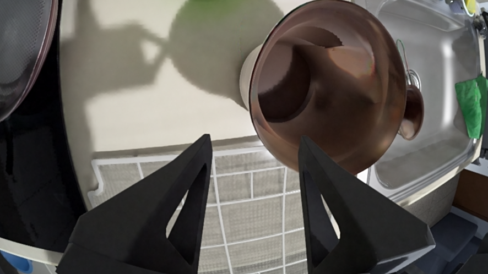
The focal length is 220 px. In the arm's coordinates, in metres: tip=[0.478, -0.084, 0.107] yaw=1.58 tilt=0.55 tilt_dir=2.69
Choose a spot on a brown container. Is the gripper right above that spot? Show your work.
Brown container: pixel (313, 66)
Going straight down, the gripper lands at: (220, 105)
Offset right in the picture: about 0.134 m
Offset up in the picture: about 0.058 m
Picture right, in the arm's axes = (cos(yaw), sin(yaw)) = (cos(1.58), sin(1.58)) = (-0.009, 1.000)
Picture up, in the arm's axes = (-sin(yaw), cos(yaw)) = (-1.000, -0.009)
Move = offset right * picture right + offset up * picture up = 0.134 * (-0.009, 1.000) + 0.058 * (-1.000, -0.009) = (-0.059, 0.133) m
Target = tip + move = (0.478, -0.084) + (-0.059, 0.133) = (0.419, 0.049) m
Length of the move = sqrt((-0.059)^2 + 0.133^2) = 0.145 m
Lined up (within 0.02 m)? 0.145 >= 0.02, so no
